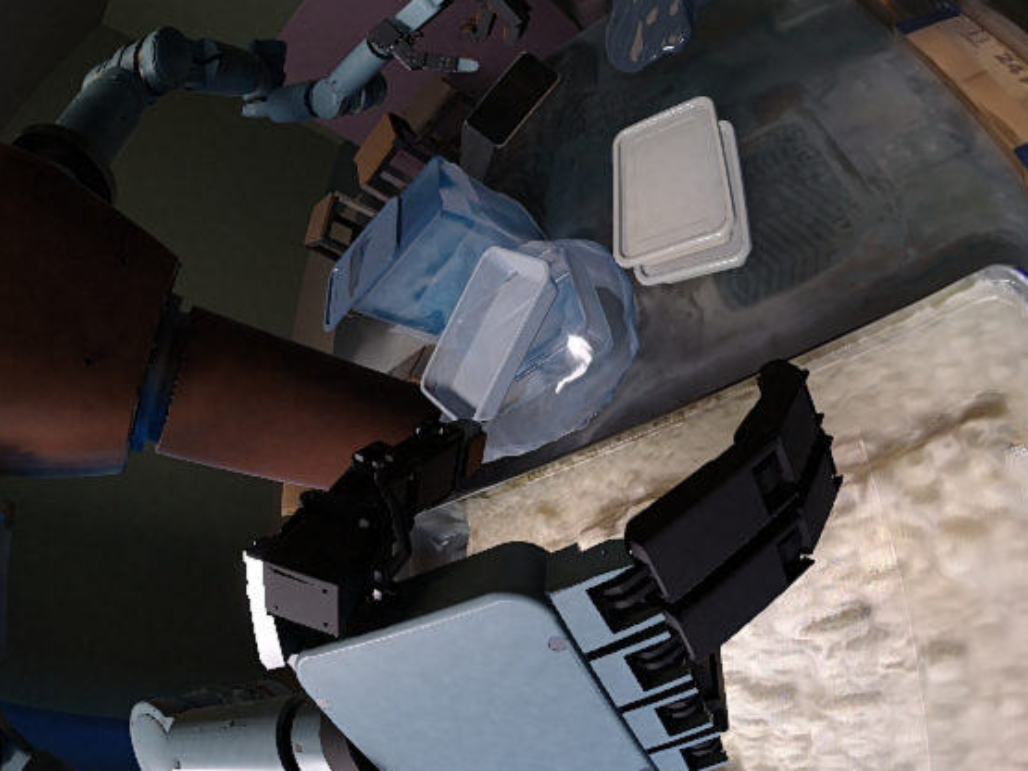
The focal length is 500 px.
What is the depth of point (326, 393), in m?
0.472
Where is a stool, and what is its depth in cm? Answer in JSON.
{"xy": [371, 164], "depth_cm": 134.5}
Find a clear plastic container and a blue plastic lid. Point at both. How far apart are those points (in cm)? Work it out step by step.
Clear plastic container: at (475, 347), depth ≈ 46.8 cm
Blue plastic lid: at (380, 254), depth ≈ 48.5 cm
Difference across the image ≈ 15.0 cm
Depth difference = 48.5 - 46.8 = 1.7 cm
Total distance = √(difference across the image² + depth difference²) = √(15.0² + 1.7²) = 15.1 cm
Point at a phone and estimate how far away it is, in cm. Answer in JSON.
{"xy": [512, 108], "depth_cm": 63.4}
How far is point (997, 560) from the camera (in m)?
0.178
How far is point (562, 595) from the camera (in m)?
0.117
